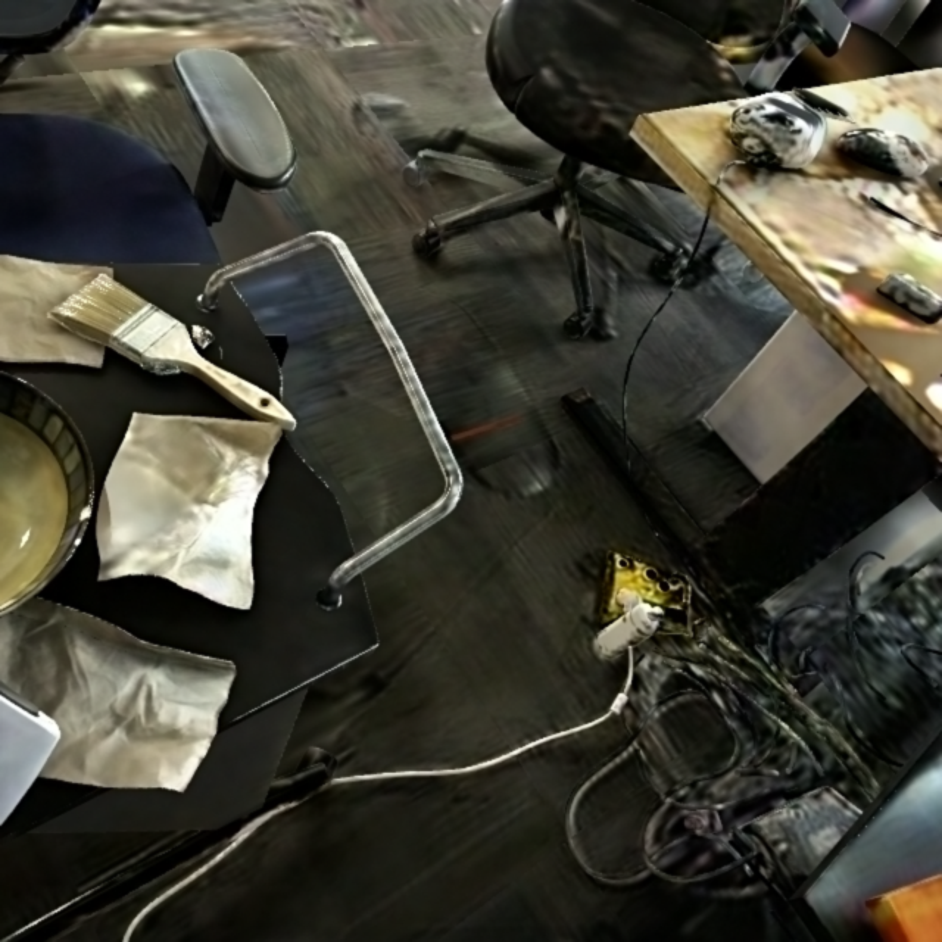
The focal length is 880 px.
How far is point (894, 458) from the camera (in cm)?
131.4
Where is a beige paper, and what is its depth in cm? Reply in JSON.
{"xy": [164, 486], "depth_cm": 64.6}
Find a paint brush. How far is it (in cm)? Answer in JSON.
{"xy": [137, 340], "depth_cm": 69.2}
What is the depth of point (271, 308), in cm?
171.5
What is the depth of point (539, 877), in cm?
128.7
